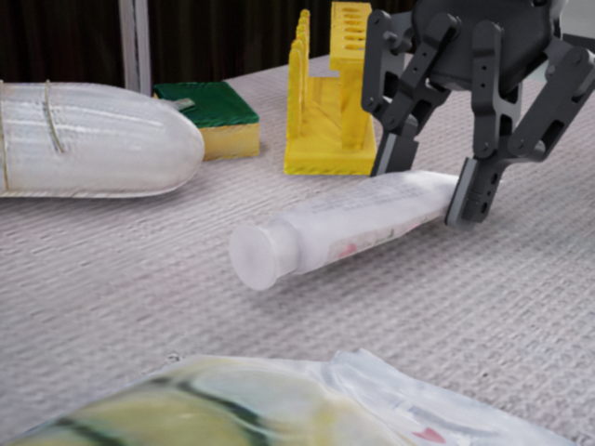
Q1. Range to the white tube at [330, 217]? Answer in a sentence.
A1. The camera is separated from the white tube at [330, 217] by 354 millimetres.

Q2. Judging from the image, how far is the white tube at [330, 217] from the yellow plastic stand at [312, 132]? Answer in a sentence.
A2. A straight line from the white tube at [330, 217] to the yellow plastic stand at [312, 132] would be 213 millimetres long.

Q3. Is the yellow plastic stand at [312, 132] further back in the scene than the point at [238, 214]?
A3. yep

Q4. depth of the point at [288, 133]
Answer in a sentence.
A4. The point at [288, 133] lies at roughly 543 millimetres from the camera.

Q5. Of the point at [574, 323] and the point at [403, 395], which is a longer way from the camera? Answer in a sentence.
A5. Looking at the point at [574, 323] and the point at [403, 395], the one further back is the point at [574, 323].

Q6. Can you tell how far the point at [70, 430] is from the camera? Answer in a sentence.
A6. The z-distance from the camera to the point at [70, 430] is 203 millimetres.

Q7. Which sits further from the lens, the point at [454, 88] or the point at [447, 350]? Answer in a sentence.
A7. In this photo, of the point at [447, 350] and the point at [454, 88], the more distant one is the point at [454, 88].

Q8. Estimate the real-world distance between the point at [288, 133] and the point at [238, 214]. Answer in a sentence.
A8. The straight-line distance between the point at [288, 133] and the point at [238, 214] is 108 millimetres.

